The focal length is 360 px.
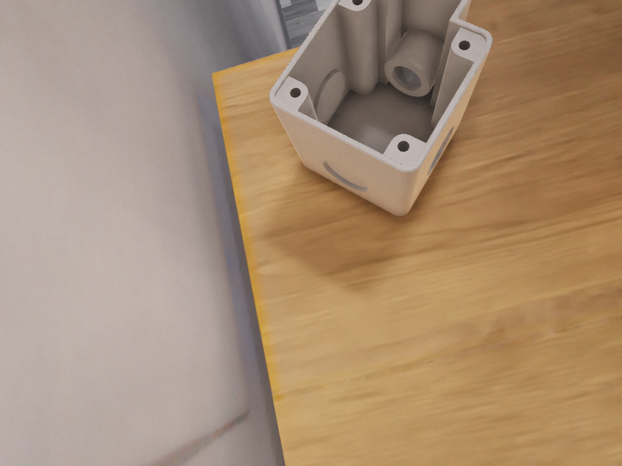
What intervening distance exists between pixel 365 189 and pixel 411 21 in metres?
0.070

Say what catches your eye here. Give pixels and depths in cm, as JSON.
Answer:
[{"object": "junction box", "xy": [352, 104], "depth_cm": 17.0}]

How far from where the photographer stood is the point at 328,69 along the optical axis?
0.143 metres

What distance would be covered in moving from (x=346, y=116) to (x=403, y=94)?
0.029 metres

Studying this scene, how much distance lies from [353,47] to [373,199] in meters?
0.061

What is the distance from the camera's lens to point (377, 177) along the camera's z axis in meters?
0.125

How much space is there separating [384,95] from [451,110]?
2.65 inches

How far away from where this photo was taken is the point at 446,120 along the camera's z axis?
0.351 feet

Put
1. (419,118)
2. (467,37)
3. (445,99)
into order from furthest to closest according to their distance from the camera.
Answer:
1. (419,118)
2. (445,99)
3. (467,37)

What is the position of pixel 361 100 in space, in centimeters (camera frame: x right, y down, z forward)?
(2.4, -6.6, 16.9)

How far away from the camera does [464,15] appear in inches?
4.71

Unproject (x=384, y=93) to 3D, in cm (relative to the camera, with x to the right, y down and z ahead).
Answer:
(3.5, -6.9, 16.8)

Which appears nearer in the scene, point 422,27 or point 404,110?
point 422,27

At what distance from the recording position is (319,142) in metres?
0.126

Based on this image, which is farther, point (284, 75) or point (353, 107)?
point (353, 107)

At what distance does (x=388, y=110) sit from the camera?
0.166 metres

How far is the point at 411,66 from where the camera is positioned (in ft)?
0.461

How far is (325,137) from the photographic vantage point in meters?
0.118
